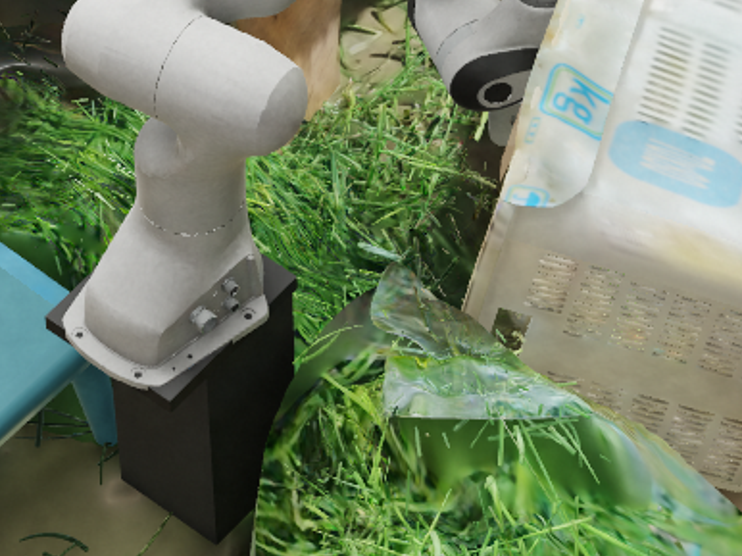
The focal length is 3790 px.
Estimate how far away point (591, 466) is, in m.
3.875
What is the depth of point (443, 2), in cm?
416.1
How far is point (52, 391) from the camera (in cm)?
408.0
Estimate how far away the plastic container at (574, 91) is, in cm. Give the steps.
Real size: about 9.0 cm
Edge pixels: (529, 77), (611, 102)
Size in the image = sqrt((611 - 529)^2 + (102 - 77)^2) = 86 px
Depth = focal length * real size / size in the image = 3790 * 9.0 / 86 = 396.6 cm
